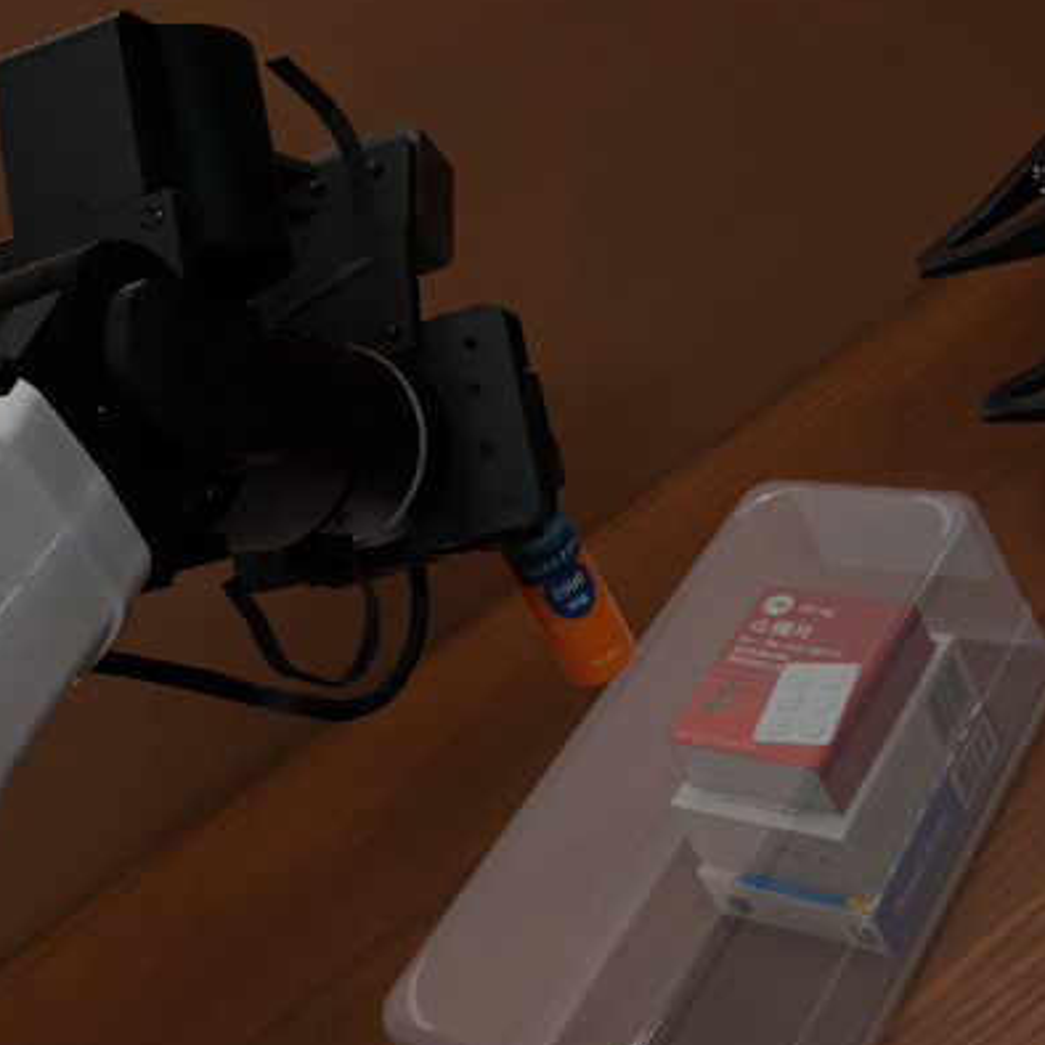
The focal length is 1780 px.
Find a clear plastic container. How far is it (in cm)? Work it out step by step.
Position in the image: (908, 706)
Edges: (573, 732), (912, 974)
Span in the image = sqrt((912 - 573)^2 + (974 - 732)^2) = 417 px
Physical span ≈ 15.6 cm
Depth = focal length * physical span / span in the image = 1780 * 15.6 / 417 = 66.6 cm
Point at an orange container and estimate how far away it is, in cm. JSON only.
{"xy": [579, 606], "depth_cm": 61.8}
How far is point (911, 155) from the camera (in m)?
1.02
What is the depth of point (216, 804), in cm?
91.8
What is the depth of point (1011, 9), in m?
1.02
